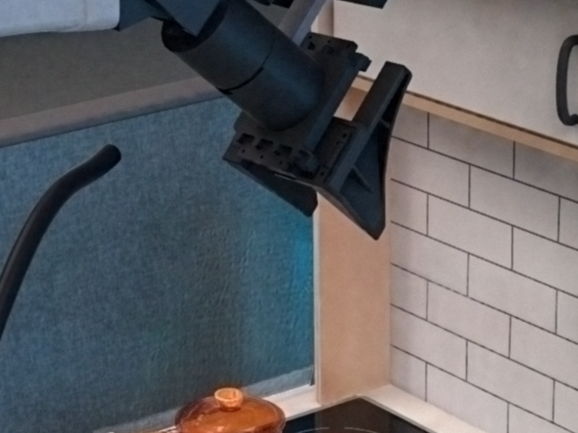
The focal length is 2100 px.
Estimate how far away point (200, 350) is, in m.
1.925
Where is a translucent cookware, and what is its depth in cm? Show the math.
Position in the image: (214, 422)
Edges: (178, 414), (281, 414)
Span in the image = 281 - 178 = 103 px
True span ≈ 8.2 cm
Depth = focal length × true span / span in the image = 2100 × 8.2 / 103 = 167.2 cm
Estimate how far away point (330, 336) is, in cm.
175.1
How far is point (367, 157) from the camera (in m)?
1.417
